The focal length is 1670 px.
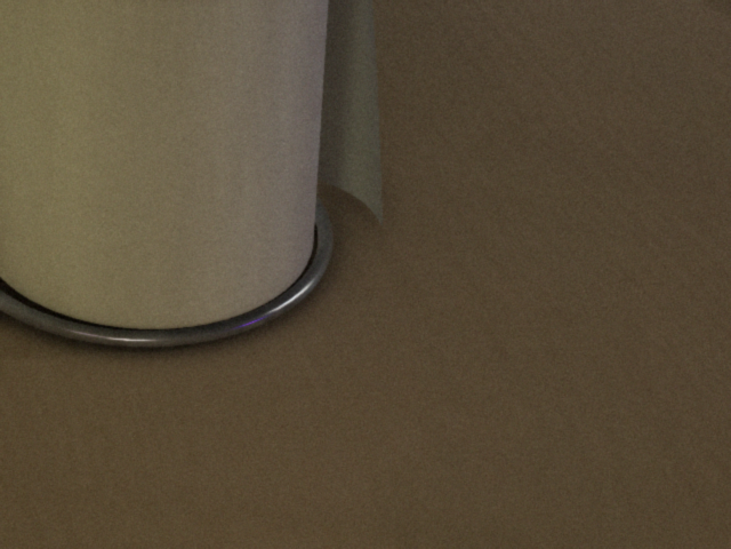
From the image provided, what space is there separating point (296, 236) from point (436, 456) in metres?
0.11

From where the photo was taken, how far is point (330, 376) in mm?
628

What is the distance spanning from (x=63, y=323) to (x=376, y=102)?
150 mm

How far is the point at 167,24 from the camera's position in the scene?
1.818 ft

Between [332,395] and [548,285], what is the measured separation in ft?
0.39

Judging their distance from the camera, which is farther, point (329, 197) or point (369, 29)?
point (329, 197)

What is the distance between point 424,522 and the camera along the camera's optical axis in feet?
1.86

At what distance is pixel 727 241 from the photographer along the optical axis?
2.394ft

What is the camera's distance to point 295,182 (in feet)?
2.06

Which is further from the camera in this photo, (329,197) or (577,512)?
(329,197)

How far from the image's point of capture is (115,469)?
576 millimetres

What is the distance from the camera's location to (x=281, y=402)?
613mm

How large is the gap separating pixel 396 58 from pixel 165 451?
12.58 inches

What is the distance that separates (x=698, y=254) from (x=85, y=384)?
10.75 inches

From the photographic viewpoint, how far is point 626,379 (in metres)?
0.64

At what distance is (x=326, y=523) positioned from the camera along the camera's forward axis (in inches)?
22.18

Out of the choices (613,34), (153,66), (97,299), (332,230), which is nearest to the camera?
(153,66)

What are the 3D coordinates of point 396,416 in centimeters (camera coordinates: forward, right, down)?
(61.2, 1.2, 5.2)

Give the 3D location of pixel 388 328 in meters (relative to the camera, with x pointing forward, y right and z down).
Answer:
(0.656, 0.009, 0.021)

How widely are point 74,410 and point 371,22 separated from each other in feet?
0.61

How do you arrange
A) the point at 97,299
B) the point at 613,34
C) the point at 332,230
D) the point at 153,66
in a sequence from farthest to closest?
1. the point at 613,34
2. the point at 332,230
3. the point at 97,299
4. the point at 153,66

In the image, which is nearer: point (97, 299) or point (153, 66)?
point (153, 66)

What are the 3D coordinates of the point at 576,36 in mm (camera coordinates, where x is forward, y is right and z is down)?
(881, 111, -126)
